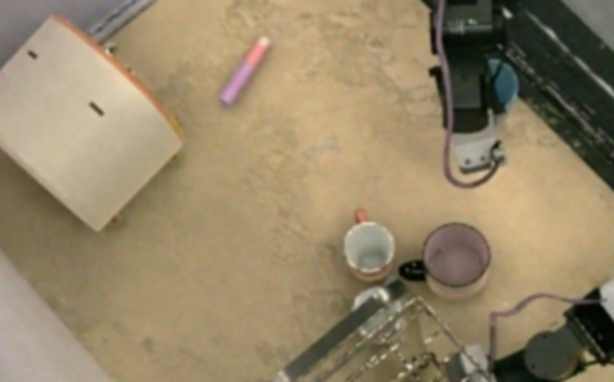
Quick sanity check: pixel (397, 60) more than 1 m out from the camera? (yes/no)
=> Yes.
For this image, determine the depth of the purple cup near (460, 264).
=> Around 1.8 m.
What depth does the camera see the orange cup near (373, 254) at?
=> Around 1.8 m.
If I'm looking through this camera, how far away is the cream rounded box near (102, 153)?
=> Around 1.7 m.
